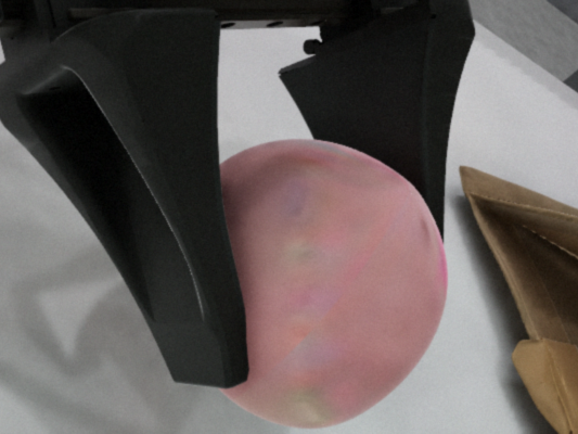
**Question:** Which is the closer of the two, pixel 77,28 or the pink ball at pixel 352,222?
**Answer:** Pixel 77,28.

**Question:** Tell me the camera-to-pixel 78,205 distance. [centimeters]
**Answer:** Approximately 15.1 centimetres.

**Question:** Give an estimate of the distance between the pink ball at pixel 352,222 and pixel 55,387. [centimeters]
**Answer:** Approximately 9.1 centimetres.

